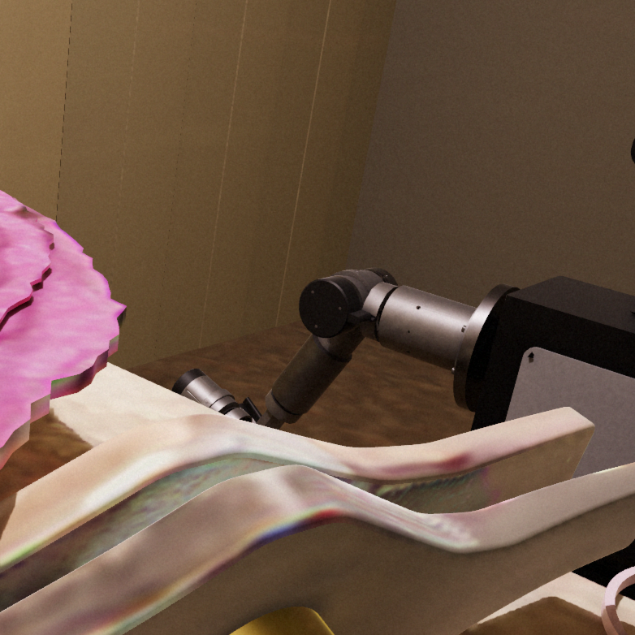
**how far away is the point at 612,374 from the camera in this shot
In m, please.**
It's roughly 0.92 meters from the lens.

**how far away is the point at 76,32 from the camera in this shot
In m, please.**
It's roughly 2.12 meters from the lens.

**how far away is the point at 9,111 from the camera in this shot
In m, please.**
It's roughly 2.01 meters from the lens.

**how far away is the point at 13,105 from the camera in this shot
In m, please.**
It's roughly 2.02 meters from the lens.

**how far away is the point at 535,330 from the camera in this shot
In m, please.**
It's roughly 0.96 meters from the lens.

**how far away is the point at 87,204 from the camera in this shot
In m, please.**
It's roughly 2.30 meters from the lens.

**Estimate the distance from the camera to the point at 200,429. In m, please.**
I'd estimate 0.16 meters.

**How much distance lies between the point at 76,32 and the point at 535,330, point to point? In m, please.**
Straight line: 1.56 meters.

